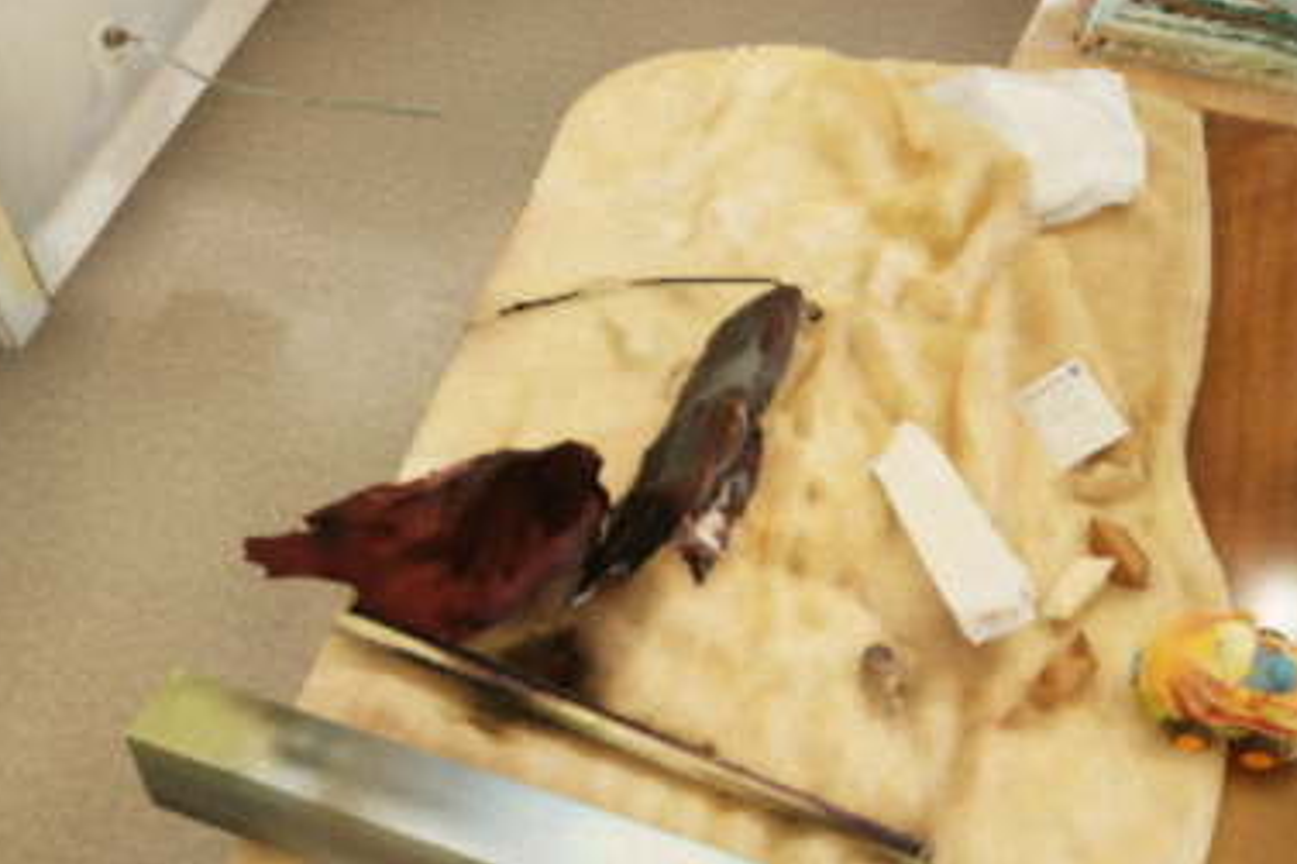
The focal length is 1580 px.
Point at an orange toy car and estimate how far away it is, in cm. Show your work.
Location: (1188, 683)
Opposite edges: (1221, 732), (1253, 616)
Apparent size = √((1253 − 1221)² + (732 − 616)²) = 120 px
Real size ≈ 8.0 cm
Distance from the camera = focal length × real size ÷ apparent size = 1580 × 8.0 ÷ 120 = 105.3 cm
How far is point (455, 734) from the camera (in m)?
1.074
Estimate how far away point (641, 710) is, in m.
1.084
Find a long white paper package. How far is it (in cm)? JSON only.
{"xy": [909, 480], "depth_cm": 113.7}
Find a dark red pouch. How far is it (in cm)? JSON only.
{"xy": [459, 549], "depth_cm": 114.0}
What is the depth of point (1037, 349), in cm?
125.7
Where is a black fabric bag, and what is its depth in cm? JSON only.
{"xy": [703, 514], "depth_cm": 116.1}
